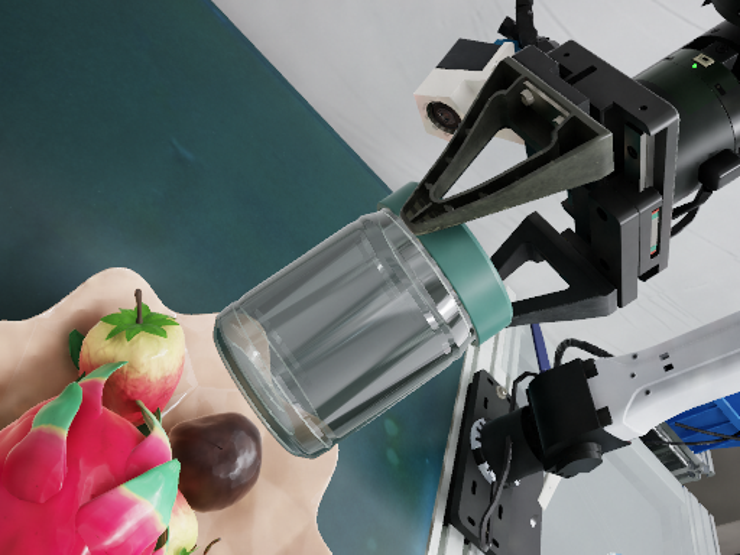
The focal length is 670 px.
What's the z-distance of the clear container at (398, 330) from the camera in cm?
25
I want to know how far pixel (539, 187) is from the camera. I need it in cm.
24
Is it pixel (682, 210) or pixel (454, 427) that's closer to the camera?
pixel (682, 210)
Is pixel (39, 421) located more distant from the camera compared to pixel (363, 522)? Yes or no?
No.
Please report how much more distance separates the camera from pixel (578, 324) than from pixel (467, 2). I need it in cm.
22
